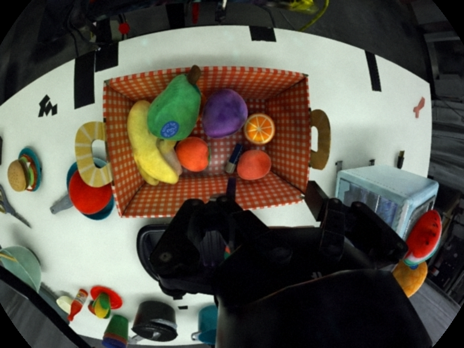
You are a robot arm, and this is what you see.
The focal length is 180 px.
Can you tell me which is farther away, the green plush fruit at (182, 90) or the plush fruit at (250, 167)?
The plush fruit.
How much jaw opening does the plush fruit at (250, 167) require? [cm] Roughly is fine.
Around 5 centimeters.
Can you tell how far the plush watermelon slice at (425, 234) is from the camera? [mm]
Around 175 millimeters.
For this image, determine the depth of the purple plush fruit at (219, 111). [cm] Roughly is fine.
Around 22 centimeters.
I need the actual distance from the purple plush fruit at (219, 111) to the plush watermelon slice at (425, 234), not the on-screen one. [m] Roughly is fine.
Around 0.40 meters.
